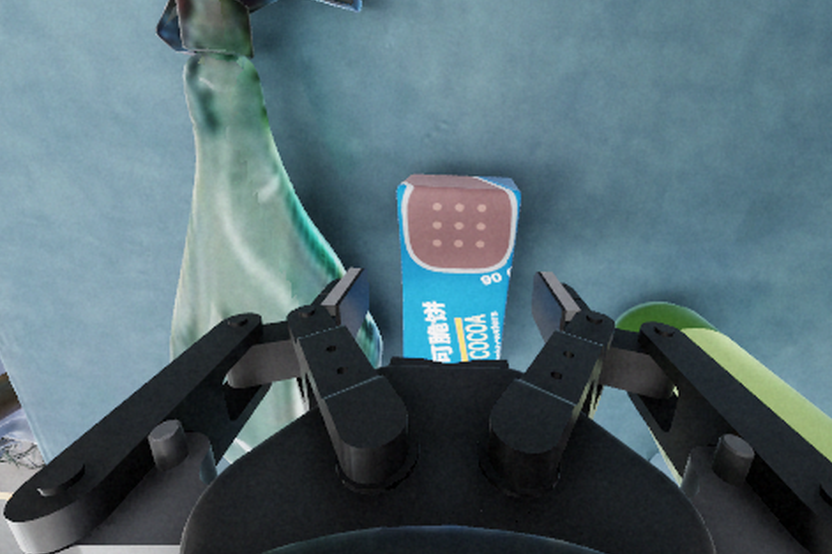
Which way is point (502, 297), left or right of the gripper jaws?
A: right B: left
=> A: right
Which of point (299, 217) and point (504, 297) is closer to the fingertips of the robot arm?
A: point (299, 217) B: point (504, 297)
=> B: point (504, 297)
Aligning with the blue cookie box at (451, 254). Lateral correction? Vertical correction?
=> right 0.0 centimetres and up 1.3 centimetres
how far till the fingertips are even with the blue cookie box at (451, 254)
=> 0.7 centimetres
